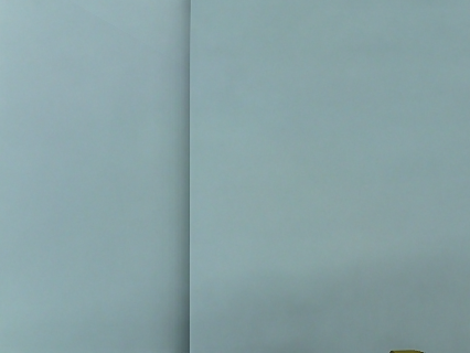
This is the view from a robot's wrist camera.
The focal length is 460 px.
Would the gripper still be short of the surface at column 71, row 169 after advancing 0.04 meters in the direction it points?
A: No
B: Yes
B
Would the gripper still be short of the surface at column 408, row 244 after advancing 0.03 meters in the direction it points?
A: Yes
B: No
A
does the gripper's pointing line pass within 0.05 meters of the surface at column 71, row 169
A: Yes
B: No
B
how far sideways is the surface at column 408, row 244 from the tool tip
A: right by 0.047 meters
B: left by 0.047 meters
A
